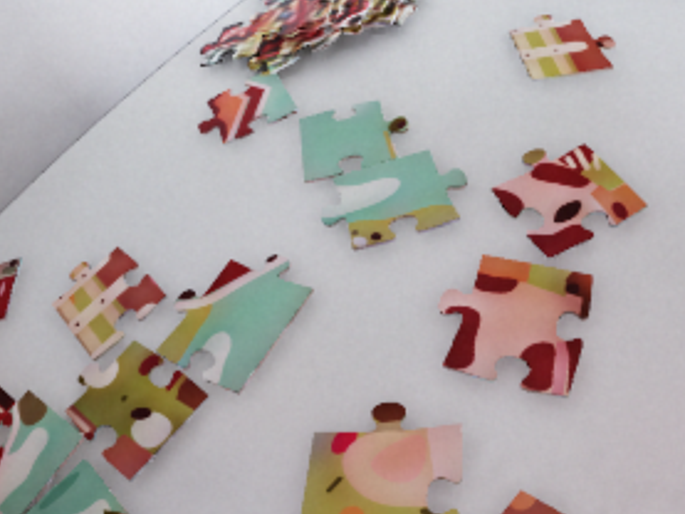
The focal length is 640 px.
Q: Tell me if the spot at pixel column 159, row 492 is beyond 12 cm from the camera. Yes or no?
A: yes
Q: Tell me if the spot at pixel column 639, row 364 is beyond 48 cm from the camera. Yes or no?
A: no
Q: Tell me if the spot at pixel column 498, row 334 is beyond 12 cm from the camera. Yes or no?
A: yes
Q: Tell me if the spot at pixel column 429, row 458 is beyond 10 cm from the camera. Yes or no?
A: yes
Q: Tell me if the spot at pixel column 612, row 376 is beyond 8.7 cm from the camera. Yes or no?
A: yes
